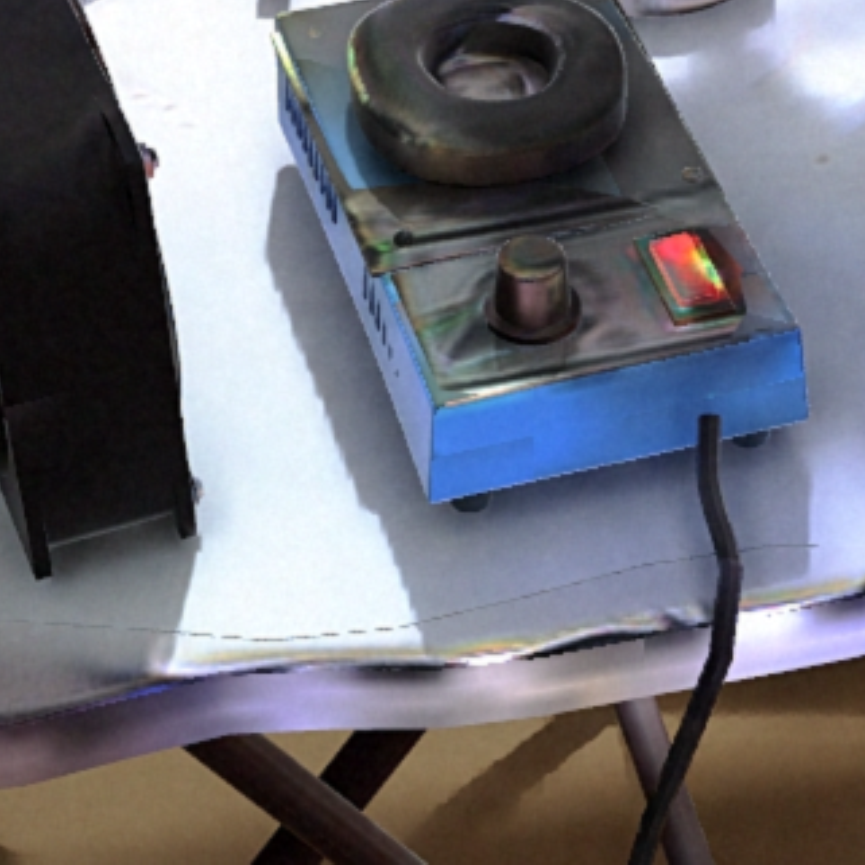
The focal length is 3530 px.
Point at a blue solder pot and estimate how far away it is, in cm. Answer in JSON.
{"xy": [534, 208], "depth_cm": 85.1}
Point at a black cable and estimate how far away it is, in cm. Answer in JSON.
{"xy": [712, 445], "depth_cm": 81.3}
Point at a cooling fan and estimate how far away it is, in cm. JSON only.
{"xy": [55, 249], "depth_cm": 75.9}
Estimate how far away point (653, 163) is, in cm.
86.1
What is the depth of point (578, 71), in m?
0.86
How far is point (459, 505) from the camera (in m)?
0.83
